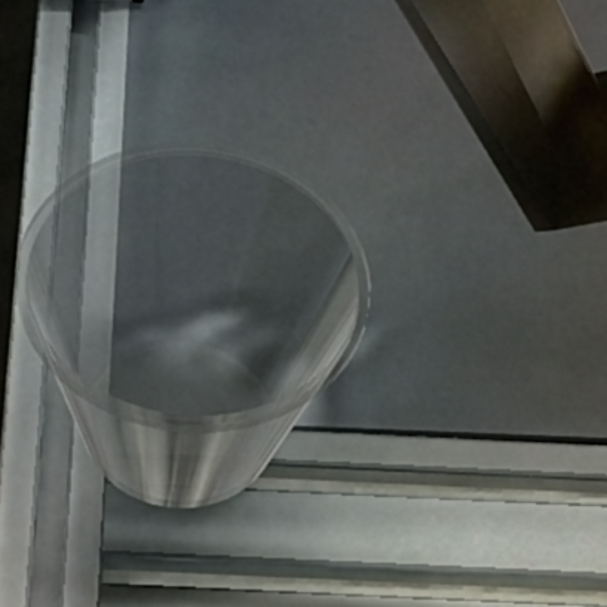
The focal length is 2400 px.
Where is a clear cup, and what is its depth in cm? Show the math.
Pixel: (171, 342)
Endpoints: (78, 429), (287, 167)
Apparent size = √((287 − 78)² + (429 − 167)²) = 335 px
Actual size ≈ 8.9 cm
Distance = focal length × actual size ÷ apparent size = 2400 × 8.9 ÷ 335 = 63.8 cm
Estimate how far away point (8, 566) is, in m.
0.641
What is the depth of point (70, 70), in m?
0.752
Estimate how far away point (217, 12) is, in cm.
75.8
